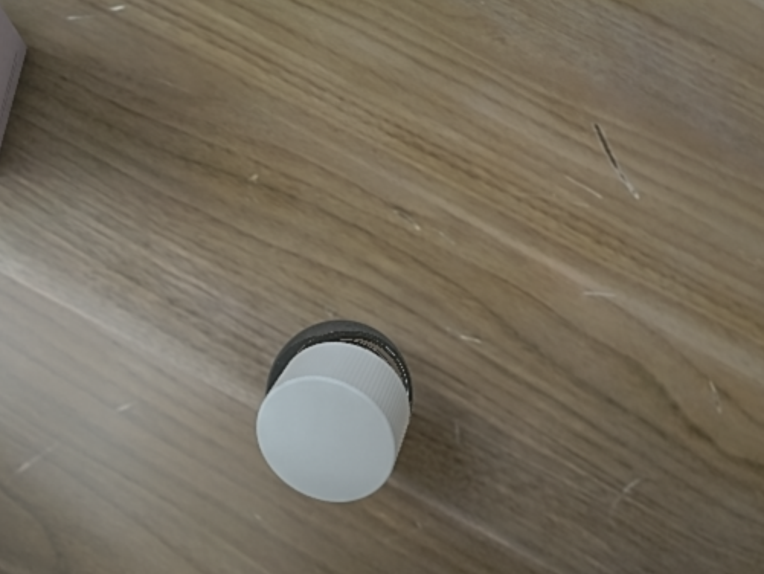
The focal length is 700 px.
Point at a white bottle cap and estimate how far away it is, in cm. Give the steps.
Position in the image: (328, 409)
Edge pixels: (307, 495), (357, 346)
Apparent span = √((357 − 307)² + (495 − 346)²) = 157 px
True span ≈ 4.1 cm
Distance from the camera = focal length × true span / apparent span = 700 × 4.1 / 157 = 18.3 cm
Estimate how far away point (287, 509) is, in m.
0.253
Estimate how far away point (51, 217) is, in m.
0.268
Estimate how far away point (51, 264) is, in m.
0.263
